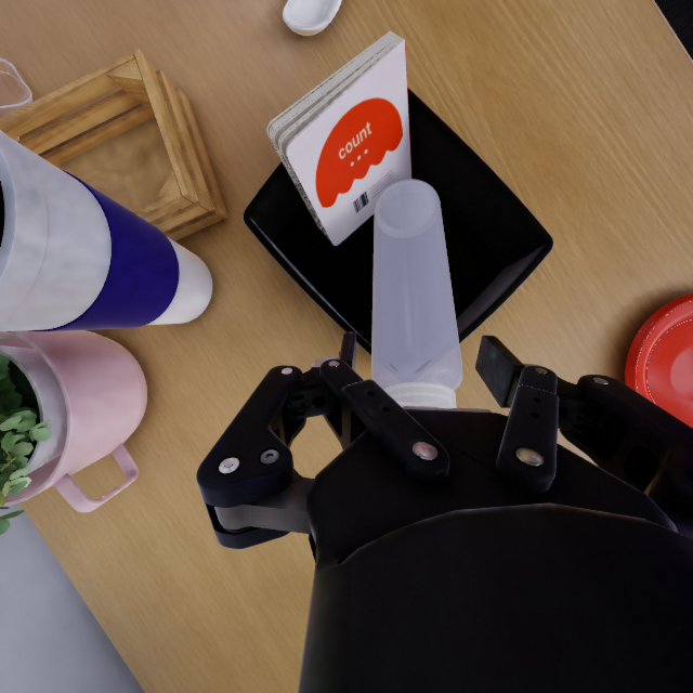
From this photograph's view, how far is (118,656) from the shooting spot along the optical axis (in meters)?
0.317

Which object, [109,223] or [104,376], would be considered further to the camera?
[104,376]

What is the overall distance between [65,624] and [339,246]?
47.8cm

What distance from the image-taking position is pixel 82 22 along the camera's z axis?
0.258m

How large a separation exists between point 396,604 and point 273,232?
0.252m

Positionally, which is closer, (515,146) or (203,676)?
(515,146)

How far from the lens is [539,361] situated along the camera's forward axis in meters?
0.249

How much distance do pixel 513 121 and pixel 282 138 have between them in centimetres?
21.1

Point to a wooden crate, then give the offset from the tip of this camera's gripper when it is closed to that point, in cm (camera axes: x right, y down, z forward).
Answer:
[140, 149], offset (-22.7, -17.6, 8.7)

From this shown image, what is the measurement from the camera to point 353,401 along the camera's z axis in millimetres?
92

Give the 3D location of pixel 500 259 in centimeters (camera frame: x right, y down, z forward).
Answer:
(13.0, -7.3, 23.8)

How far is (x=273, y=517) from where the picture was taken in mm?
73

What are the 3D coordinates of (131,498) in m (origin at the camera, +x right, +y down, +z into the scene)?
(-0.209, 0.148, 0.276)

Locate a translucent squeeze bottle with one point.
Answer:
(415, 238)

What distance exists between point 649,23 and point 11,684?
781 millimetres

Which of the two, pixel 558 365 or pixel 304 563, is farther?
pixel 304 563

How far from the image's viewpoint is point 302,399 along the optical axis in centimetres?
11.6

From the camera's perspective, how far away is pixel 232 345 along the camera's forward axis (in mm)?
264

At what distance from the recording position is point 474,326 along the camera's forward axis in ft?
0.608
